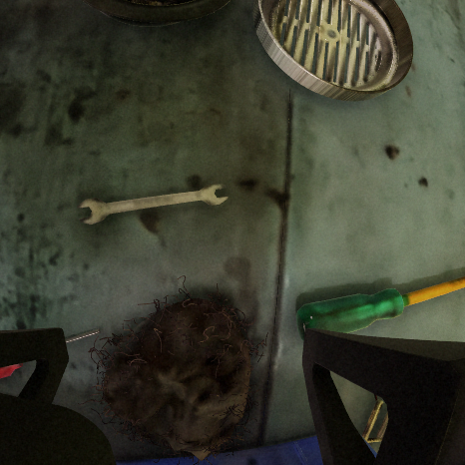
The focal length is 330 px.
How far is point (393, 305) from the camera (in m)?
0.196
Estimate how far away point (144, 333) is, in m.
0.179
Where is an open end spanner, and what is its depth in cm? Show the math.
Pixel: (205, 196)
Opposite edges: (91, 211), (215, 195)
Apparent size = sqrt((215 - 91)^2 + (211 - 195)^2) = 125 px
Real size: about 7.4 cm
Distance from the camera = focal length * real size / apparent size = 330 * 7.4 / 125 = 19.5 cm
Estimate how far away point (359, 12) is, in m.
0.196
